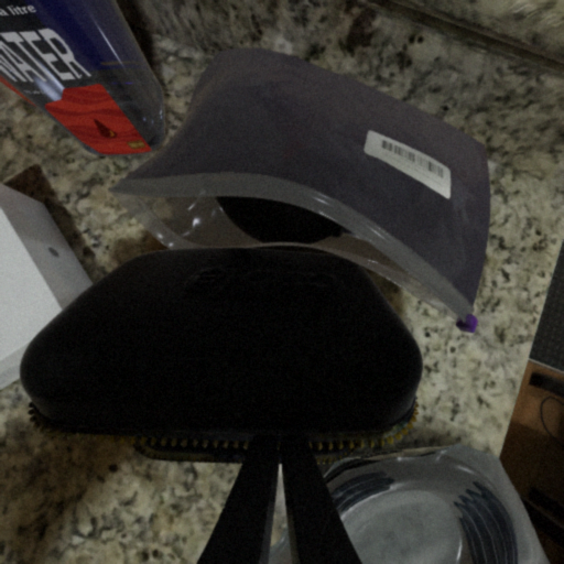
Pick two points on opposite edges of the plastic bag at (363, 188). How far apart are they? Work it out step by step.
Actual span ≈ 16.9 cm
Edges: (172, 135), (488, 224)
Span in pixels = √((488 − 172)² + (224 − 135)²) = 328 px
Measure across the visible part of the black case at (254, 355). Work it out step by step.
Actual span ≈ 11.9 cm
Edges: (24, 352), (421, 358)
Span in pixels = √((421 − 24)² + (358 − 352)²) = 397 px
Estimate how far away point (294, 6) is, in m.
0.169
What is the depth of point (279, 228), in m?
0.159
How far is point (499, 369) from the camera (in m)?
0.205
